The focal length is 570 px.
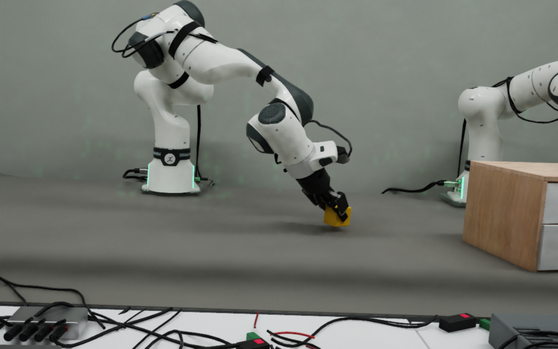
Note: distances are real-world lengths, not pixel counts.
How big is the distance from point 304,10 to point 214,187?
71.2 cm

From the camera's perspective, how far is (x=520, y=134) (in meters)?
2.142

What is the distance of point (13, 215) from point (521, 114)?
175.7 cm

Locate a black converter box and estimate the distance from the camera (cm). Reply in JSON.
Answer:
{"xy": [460, 321], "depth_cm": 87.9}

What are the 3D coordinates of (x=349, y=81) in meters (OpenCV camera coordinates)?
(0.255, -0.339, 2.074)

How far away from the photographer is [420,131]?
6.944ft

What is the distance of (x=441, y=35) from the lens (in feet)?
6.798

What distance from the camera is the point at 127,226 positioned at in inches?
55.21

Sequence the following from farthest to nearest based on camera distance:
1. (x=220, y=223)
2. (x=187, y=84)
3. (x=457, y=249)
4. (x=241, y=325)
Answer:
(x=187, y=84) → (x=220, y=223) → (x=457, y=249) → (x=241, y=325)

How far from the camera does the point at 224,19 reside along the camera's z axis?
2016 millimetres

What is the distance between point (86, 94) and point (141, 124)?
0.219m

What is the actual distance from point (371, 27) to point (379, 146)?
43.2cm

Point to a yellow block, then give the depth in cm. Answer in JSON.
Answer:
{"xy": [328, 220], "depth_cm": 148.0}

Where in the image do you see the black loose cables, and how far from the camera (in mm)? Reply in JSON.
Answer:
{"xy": [101, 324], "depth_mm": 806}

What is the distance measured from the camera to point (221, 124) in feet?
6.781

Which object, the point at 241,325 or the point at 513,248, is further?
the point at 513,248

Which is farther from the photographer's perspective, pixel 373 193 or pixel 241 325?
pixel 373 193

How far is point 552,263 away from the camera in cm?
120.7

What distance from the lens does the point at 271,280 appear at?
41.57 inches

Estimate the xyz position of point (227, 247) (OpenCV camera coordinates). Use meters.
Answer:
(-0.114, 0.162, 1.263)
